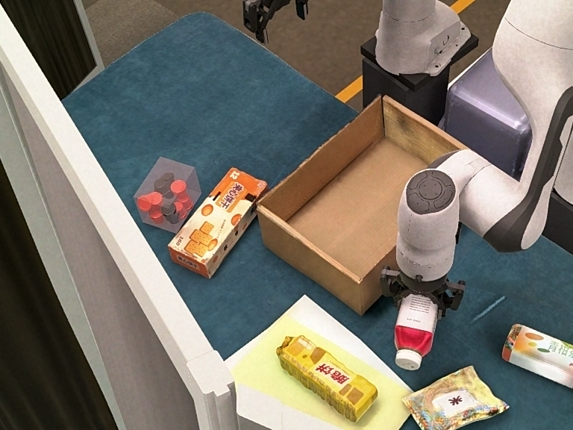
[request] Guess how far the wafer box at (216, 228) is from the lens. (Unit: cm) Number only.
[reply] 167
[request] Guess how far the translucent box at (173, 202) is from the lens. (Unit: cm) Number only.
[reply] 168
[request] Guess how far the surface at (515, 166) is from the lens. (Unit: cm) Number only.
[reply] 188
